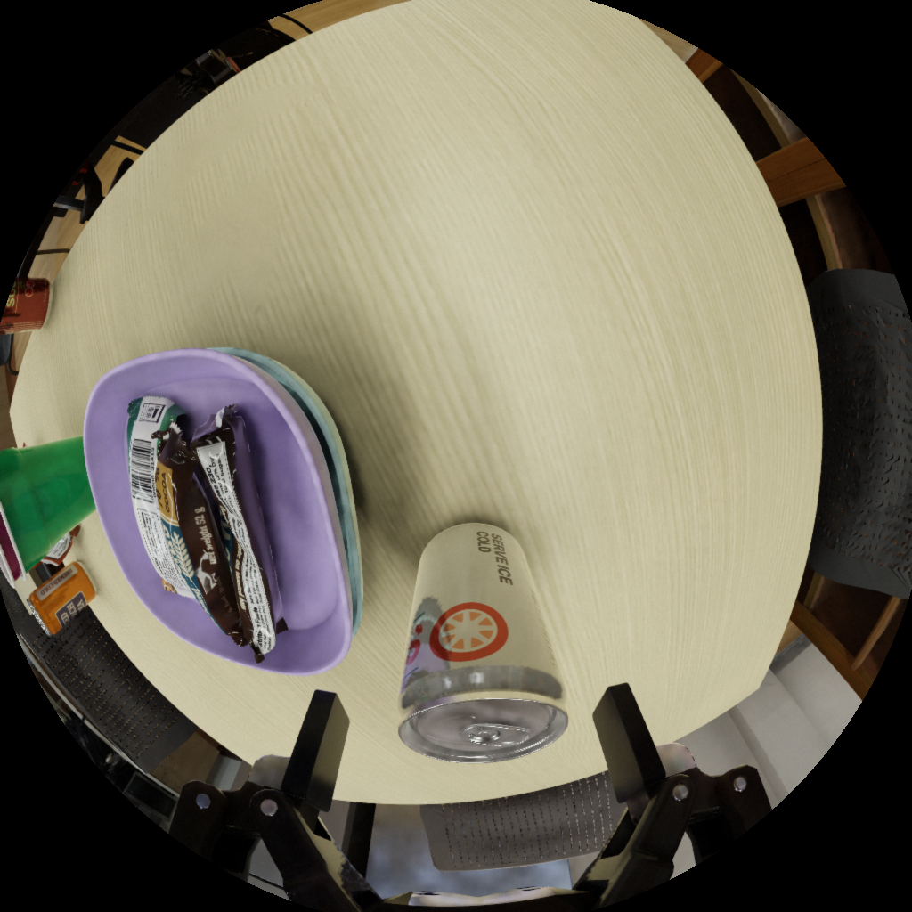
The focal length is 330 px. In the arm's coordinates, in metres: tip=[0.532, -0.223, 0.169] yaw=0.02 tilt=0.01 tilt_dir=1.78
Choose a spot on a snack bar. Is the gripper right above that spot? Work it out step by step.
Snack bar: at (234, 504)
Spot straight below the gripper: (467, 562)
Gap right in the picture ≈ -0.096 m
Gap up in the picture ≈ 0.050 m
Picture right, in the arm's axes = (cos(yaw), sin(yaw)) = (cos(0.02), sin(0.02)) = (1.000, 0.020)
Picture up, in the arm's axes = (-sin(yaw), cos(yaw)) = (-0.020, 1.000)
Move = gap right * picture right + gap up * picture up = -0.096 * (1.000, 0.020) + 0.050 * (-0.020, 1.000) = (-0.097, 0.048) m
Target = tip + move = (0.532, -0.223) + (-0.097, 0.048) = (0.435, -0.175) m
Distance to move = sqrt((-0.097)^2 + 0.048^2) = 0.108 m
Lined up (within 0.02 m)? 0.108 >= 0.02, so no
